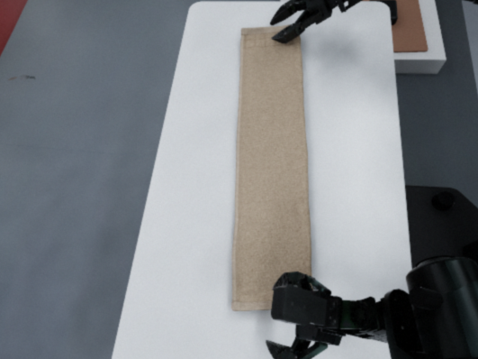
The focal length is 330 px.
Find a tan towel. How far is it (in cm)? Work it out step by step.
Position in the image: (258, 207)
Edges: (236, 167), (307, 167)
Apparent size = 307 - 236 = 71 px
True size ~ 17.0 cm
Distance = focal length * true size / apparent size = 330 * 17.0 / 71 = 79.0 cm
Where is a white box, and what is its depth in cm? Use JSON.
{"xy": [433, 38], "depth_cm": 179.2}
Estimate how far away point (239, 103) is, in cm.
88.7
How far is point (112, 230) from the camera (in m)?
1.671
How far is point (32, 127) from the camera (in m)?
1.973
